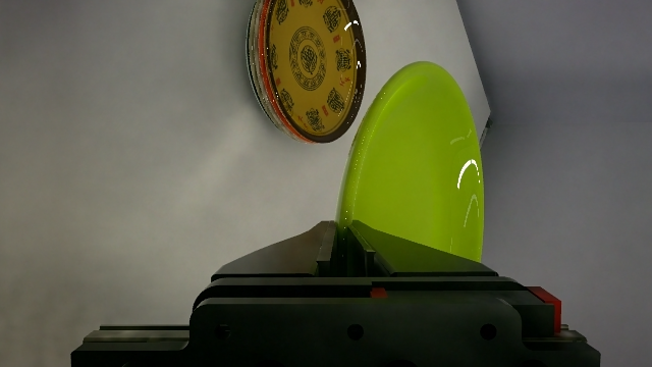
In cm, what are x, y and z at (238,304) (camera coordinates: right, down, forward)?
(-1.3, 1.8, 6.8)

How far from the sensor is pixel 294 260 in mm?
97

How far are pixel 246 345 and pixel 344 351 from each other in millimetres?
15

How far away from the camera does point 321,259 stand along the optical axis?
98 mm

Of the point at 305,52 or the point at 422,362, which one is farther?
the point at 305,52

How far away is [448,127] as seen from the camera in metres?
0.241

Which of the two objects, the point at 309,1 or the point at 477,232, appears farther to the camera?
the point at 309,1

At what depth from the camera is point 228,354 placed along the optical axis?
0.069 metres

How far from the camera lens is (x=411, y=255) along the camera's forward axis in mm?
100

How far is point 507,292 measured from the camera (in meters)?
0.080

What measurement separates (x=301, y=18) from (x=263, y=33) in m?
0.065

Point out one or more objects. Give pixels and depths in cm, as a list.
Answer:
- mustard yellow plate [332, 92]: 44.5 cm
- beige plate [258, 59]: 35.1 cm
- orange red plate [261, 25]: 34.5 cm

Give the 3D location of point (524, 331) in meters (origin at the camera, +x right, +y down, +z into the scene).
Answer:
(0.032, 0.024, 0.073)

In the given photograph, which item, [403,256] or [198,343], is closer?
[198,343]

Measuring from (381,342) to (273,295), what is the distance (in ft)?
0.069

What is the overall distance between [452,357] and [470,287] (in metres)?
0.016

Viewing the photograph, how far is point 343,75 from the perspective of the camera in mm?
456

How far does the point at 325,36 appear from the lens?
42.9 centimetres
